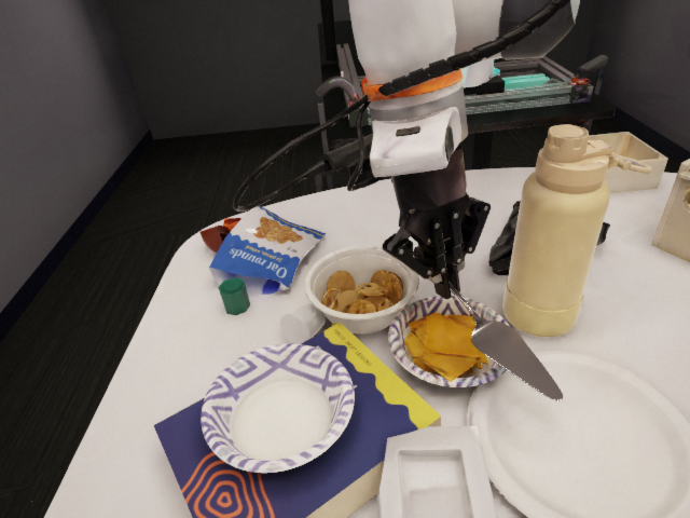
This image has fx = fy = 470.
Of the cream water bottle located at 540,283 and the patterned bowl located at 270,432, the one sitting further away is the cream water bottle.
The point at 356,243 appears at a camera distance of 81.7 cm.
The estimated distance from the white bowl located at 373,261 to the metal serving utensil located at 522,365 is 28.2 cm.
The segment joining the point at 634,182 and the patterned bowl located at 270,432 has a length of 79.1 cm.
